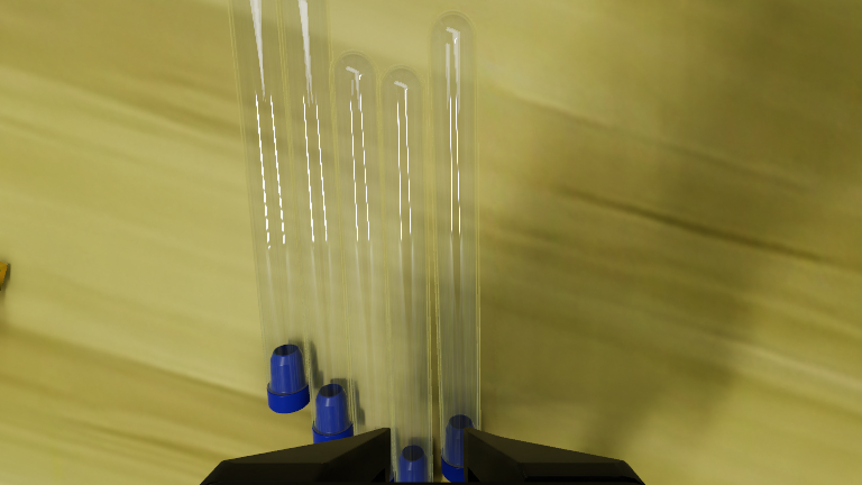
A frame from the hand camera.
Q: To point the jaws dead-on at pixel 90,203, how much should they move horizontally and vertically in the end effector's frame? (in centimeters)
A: Left: 12.5 cm / up: 8.3 cm
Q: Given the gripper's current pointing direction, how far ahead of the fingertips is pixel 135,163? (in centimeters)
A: 1.1 cm
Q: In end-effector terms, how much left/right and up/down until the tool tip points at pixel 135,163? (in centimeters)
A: Left: 10.5 cm / up: 9.7 cm
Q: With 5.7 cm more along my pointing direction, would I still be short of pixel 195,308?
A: No
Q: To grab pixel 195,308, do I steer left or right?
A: Left
